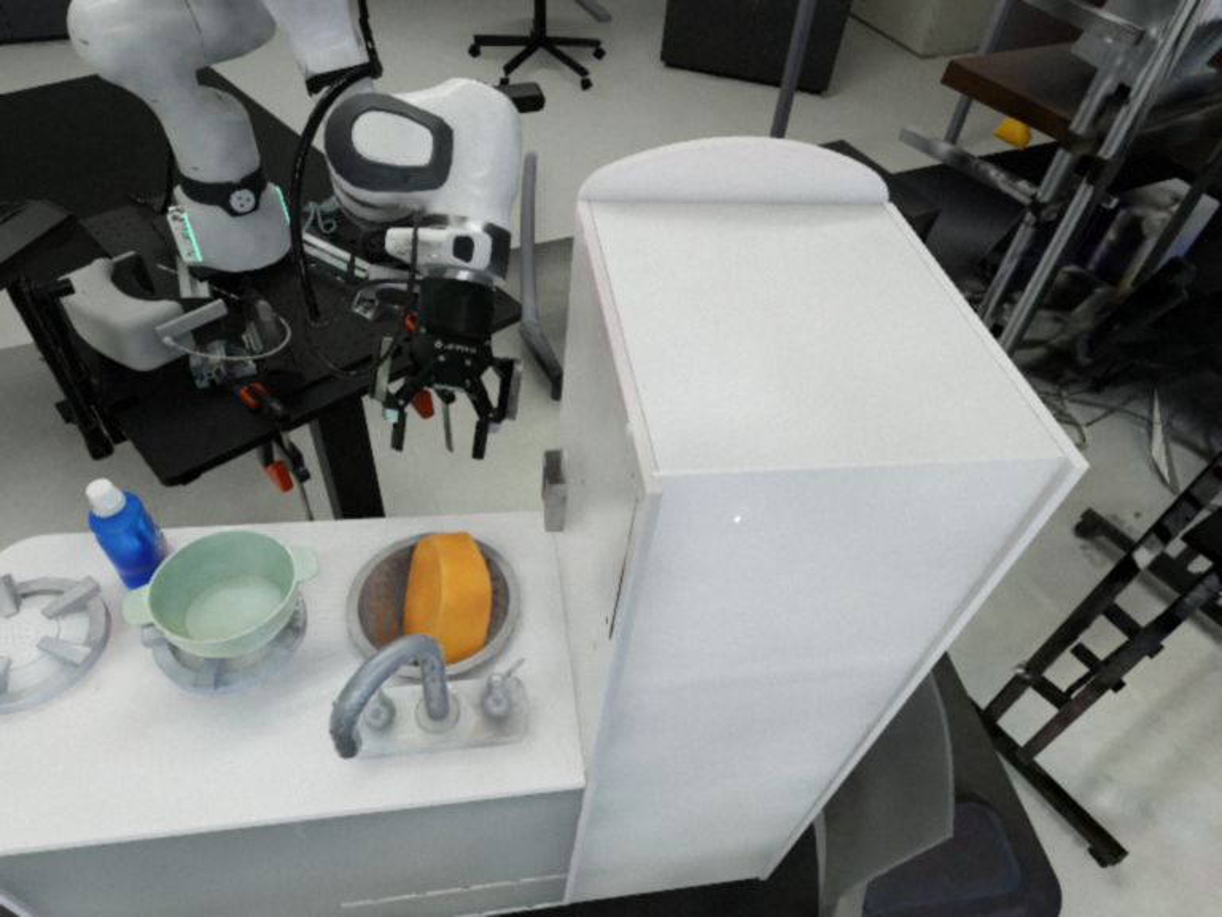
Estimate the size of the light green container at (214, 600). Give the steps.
True size ≈ 12.3 cm
Opposite edges: (163, 560), (289, 618)
Apparent size = sqrt((289 - 163)^2 + (618 - 560)^2) = 139 px
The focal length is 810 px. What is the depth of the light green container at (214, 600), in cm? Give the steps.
Distance from the camera = focal length * true size / apparent size = 810 * 12.3 / 139 = 71.7 cm
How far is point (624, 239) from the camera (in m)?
0.574
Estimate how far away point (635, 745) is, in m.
0.661
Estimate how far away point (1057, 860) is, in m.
1.534
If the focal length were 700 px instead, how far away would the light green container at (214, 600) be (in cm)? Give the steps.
Distance from the camera = focal length * true size / apparent size = 700 * 12.3 / 139 = 61.9 cm
